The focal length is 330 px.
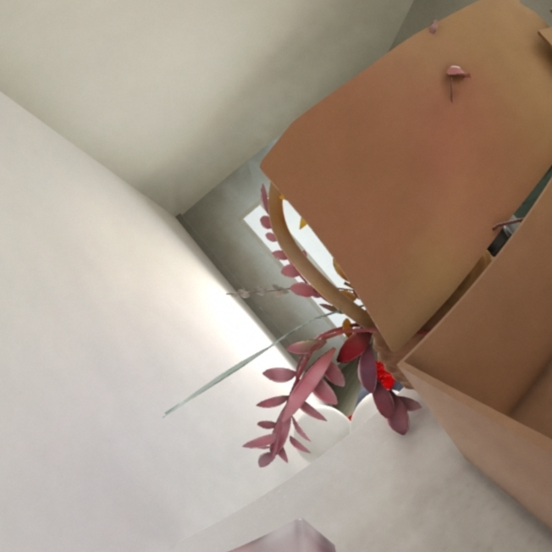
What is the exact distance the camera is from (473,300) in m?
0.186

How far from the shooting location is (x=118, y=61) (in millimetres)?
1243

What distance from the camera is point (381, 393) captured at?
0.284 m

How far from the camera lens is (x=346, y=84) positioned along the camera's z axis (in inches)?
8.34

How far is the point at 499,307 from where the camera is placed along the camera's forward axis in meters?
0.187

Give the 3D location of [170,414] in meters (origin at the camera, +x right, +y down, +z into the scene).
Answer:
(-0.228, 0.303, 0.640)

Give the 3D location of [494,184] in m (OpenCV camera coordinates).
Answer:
(0.183, -0.075, 0.223)

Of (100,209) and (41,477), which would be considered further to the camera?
(100,209)

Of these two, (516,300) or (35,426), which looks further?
(35,426)

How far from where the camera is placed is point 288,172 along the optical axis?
210 millimetres

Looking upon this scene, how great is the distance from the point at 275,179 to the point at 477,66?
0.225 metres

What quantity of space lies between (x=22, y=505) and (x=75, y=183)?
49.25 inches

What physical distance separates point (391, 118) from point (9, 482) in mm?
499

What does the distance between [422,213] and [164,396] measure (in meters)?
0.665

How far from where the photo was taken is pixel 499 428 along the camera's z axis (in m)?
0.089

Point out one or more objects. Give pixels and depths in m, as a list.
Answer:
- artificial flowers (354,345): 0.273 m
- cardboard box (378,202): 0.213 m
- wicker basket (288,239): 0.268 m

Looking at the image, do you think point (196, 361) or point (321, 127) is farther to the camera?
point (196, 361)

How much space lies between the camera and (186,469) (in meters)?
0.528
